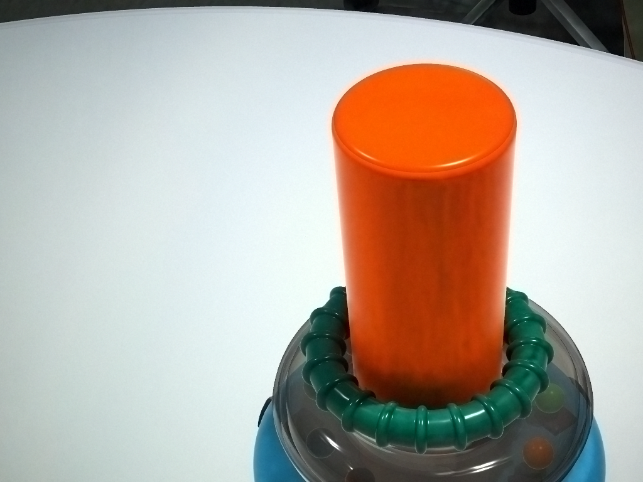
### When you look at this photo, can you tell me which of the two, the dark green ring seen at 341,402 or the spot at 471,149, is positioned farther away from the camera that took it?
The dark green ring seen at 341,402.

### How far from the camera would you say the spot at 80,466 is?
46.7 centimeters.

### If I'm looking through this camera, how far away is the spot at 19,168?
59.5 centimeters.

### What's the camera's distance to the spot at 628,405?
47.2 centimeters.

